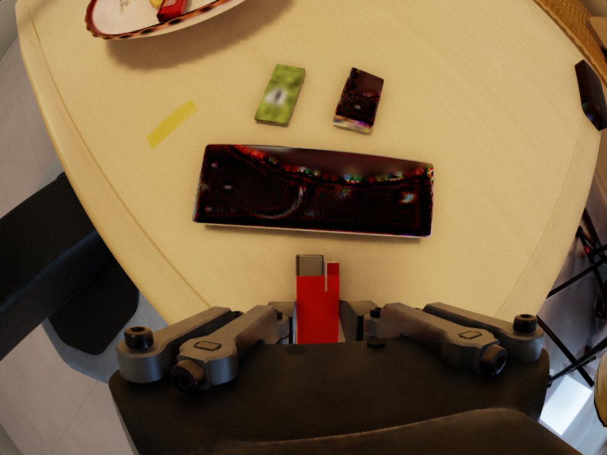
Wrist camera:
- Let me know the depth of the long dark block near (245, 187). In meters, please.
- Maybe 0.154 m.
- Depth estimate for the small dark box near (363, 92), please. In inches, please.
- 6.5 in.
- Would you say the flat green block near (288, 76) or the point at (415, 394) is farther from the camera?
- It would be the flat green block near (288, 76).
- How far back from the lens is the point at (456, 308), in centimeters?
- Somewhere near 6.4 cm.
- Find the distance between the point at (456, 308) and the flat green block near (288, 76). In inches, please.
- Roughly 7.3 in in a straight line.
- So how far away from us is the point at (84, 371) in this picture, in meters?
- Approximately 0.324 m.
